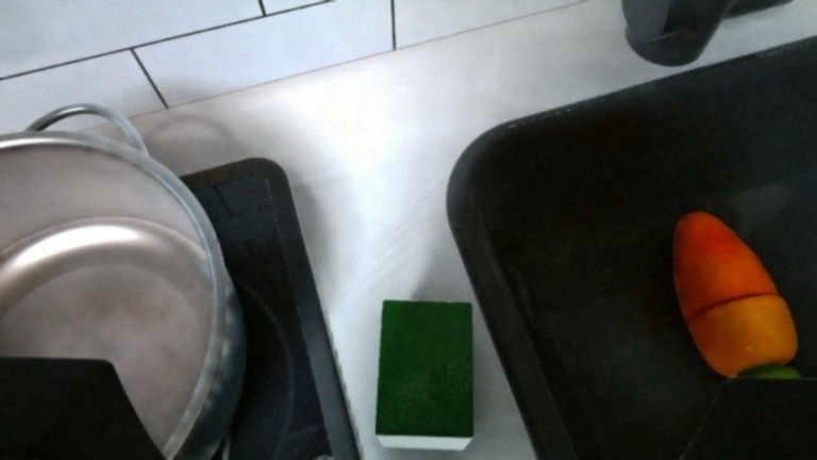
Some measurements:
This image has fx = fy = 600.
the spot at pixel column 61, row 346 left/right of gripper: Left
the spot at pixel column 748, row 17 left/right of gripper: Right
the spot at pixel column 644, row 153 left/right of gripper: Right
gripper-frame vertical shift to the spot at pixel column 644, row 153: 0.031 meters up
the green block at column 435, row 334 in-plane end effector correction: 0.004 meters to the right, 0.021 meters up
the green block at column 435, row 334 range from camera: 0.169 meters
